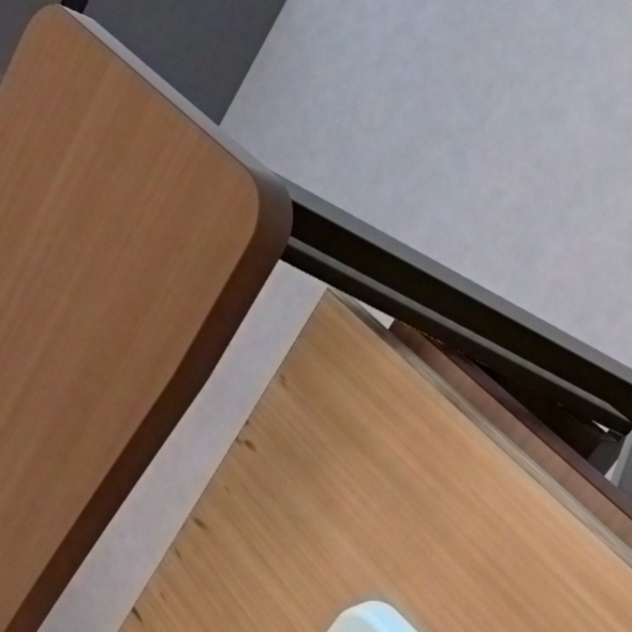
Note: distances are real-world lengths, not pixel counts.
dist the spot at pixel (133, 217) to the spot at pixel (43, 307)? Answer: 5.2 cm
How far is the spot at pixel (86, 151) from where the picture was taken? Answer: 35.4 cm
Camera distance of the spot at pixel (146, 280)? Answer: 32.6 cm
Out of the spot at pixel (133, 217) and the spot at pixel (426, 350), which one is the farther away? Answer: the spot at pixel (426, 350)
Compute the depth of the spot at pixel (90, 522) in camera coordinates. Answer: 33.8 cm
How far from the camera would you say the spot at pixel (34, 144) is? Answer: 37.4 cm
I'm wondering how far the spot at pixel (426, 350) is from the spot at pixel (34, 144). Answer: 15.8 cm
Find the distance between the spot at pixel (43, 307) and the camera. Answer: 35.9 cm
